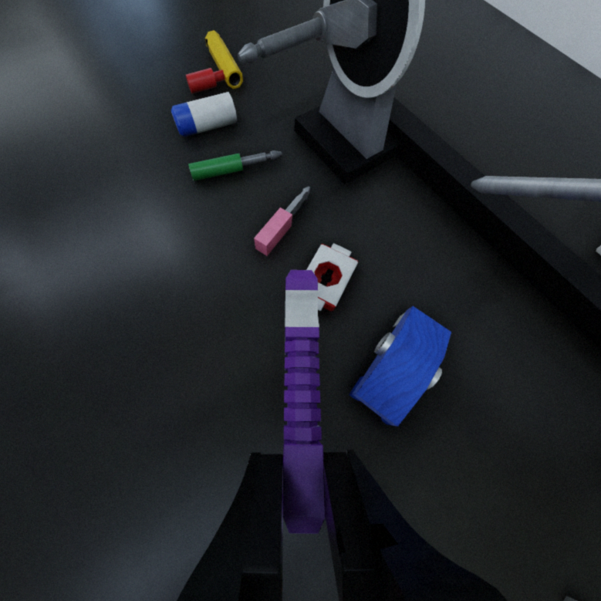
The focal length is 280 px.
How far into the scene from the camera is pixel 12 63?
279mm

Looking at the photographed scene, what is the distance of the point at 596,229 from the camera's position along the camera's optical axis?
262 mm

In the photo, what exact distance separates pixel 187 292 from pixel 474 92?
371 millimetres

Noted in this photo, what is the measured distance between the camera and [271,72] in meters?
0.303

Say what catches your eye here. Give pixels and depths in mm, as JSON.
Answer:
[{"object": "yellow bar", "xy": [210, 79], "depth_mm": 275}, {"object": "purple ribbed rod", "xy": [310, 471], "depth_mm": 110}, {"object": "red-and-white block", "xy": [338, 262], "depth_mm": 215}, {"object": "rig", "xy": [373, 19], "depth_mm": 171}]

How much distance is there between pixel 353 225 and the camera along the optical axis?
243 millimetres

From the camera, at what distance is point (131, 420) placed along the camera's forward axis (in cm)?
17.6

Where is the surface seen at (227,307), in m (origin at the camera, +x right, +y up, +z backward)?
(-0.057, -0.005, -0.208)

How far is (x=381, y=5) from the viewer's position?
6.52 inches

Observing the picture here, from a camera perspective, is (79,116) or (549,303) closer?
(549,303)

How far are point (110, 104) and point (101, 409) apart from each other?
29.3 cm

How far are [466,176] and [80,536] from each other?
366 millimetres

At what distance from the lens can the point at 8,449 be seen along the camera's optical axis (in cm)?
16.4

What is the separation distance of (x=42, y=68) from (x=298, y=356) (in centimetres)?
42.0

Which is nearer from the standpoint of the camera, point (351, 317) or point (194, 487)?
point (194, 487)

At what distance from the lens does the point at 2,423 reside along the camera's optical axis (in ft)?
0.553

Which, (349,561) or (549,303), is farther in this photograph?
(549,303)

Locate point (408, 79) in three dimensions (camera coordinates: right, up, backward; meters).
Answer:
(0.118, 0.247, -0.316)
